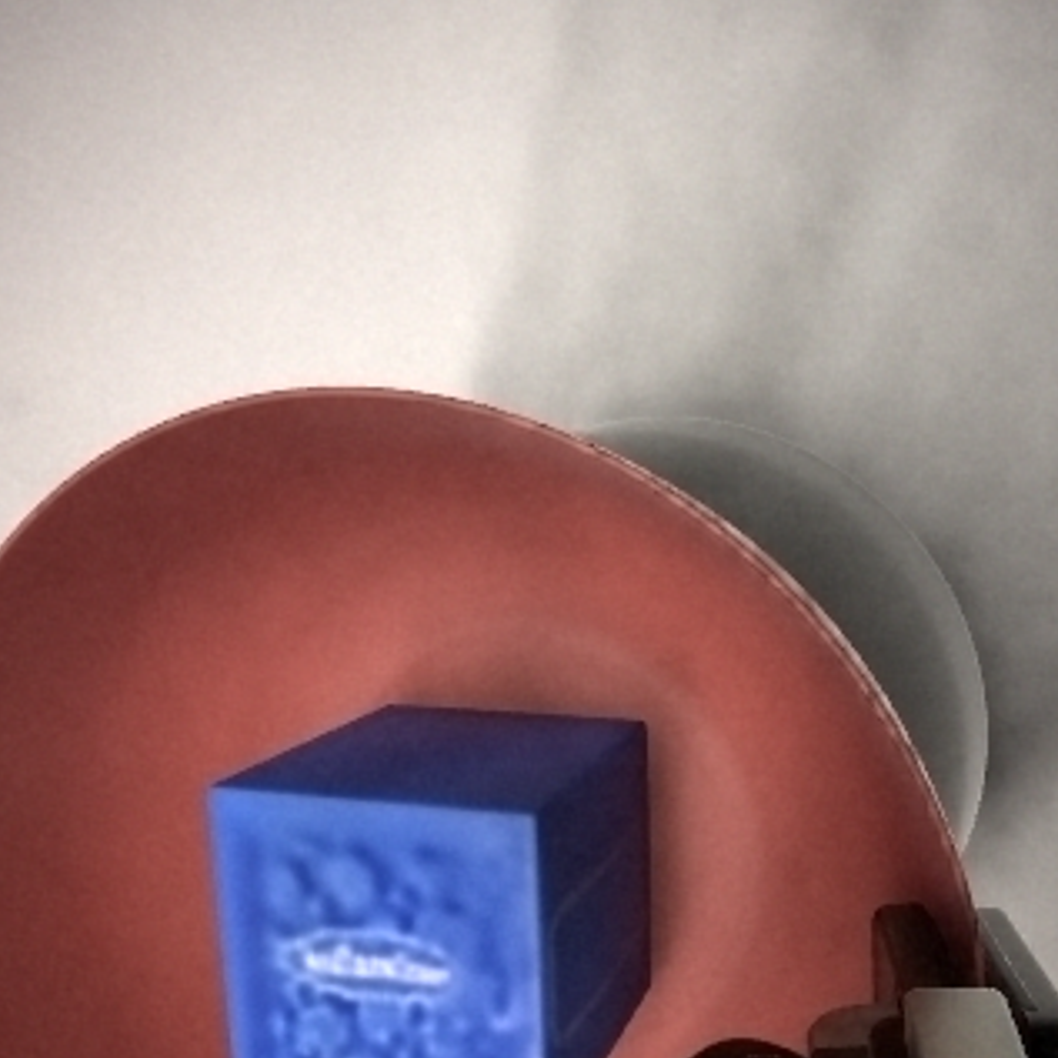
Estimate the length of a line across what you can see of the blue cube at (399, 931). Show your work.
Physical span ≈ 7.4 cm
Endpoints: (220, 931), (650, 931)
Apparent span = 650 − 220 = 430 px
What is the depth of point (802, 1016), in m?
0.202
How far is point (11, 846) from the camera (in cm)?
19.6
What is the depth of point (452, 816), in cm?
15.8
